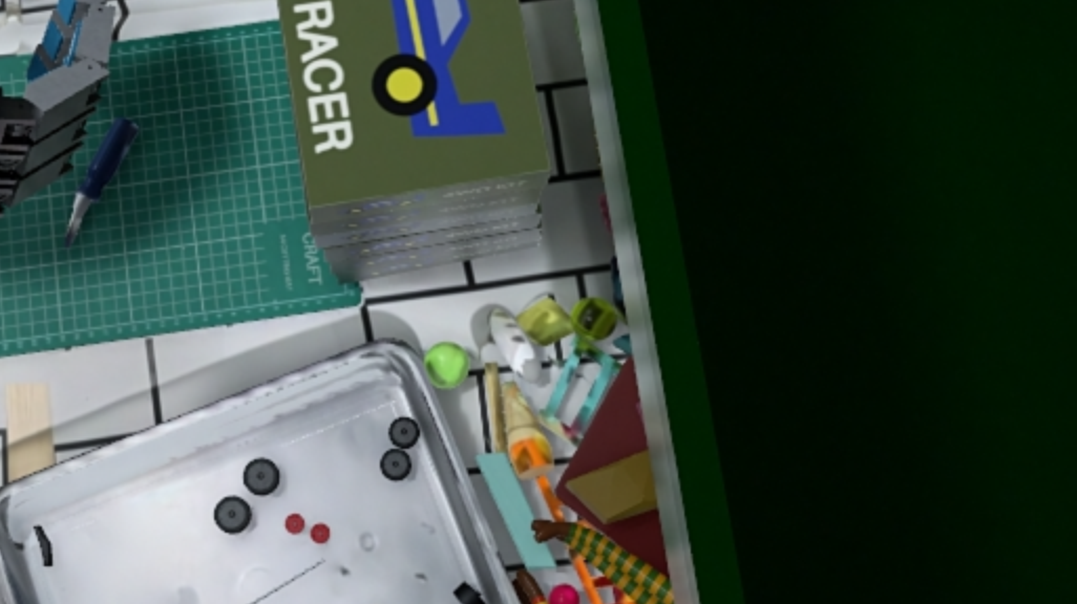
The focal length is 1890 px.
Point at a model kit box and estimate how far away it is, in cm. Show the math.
Pixel: (364, 82)
Edges: (283, 37), (518, 0)
Size in pixels = sqrt((518 - 283)^2 + (37 - 0)^2) = 238 px
Physical size: about 14.3 cm
Distance = focal length * physical size / size in pixels = 1890 * 14.3 / 238 = 113.6 cm
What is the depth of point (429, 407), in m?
1.273
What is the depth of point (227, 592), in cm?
127.0
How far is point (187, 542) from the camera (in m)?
1.280
